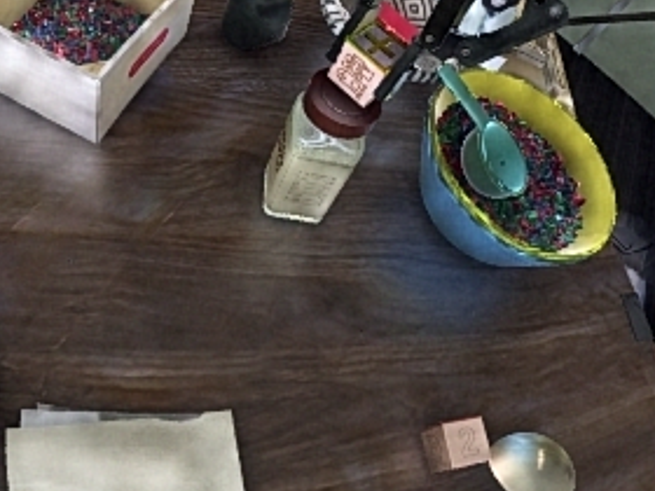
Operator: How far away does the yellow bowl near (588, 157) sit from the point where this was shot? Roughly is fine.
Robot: 16 inches
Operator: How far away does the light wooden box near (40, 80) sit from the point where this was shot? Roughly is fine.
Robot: 12 inches
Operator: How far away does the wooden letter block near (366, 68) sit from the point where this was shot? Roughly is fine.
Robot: 10 inches
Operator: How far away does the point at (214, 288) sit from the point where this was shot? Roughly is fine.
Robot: 13 inches
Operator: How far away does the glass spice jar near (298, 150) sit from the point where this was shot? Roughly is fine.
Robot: 12 inches
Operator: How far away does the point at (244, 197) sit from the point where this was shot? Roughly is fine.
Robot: 14 inches
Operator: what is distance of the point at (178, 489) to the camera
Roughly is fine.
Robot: 10 inches
